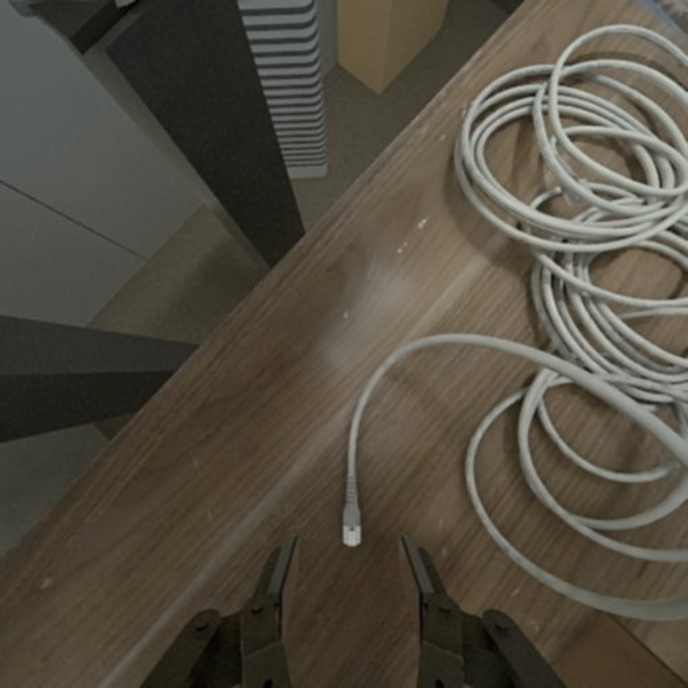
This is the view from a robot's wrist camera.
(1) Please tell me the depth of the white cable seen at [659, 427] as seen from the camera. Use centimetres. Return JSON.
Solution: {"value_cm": 7.3}
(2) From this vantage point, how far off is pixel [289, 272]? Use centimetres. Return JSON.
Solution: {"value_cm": 19.0}
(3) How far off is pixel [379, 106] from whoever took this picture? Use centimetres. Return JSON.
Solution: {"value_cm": 115.3}
